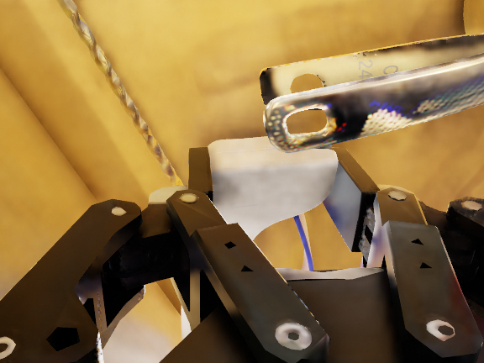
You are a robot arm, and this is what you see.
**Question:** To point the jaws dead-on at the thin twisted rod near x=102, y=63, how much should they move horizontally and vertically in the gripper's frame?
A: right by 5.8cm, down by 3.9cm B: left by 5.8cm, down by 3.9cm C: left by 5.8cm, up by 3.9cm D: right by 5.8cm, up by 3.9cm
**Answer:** C

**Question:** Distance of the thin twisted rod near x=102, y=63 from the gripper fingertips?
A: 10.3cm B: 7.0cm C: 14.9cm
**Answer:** B

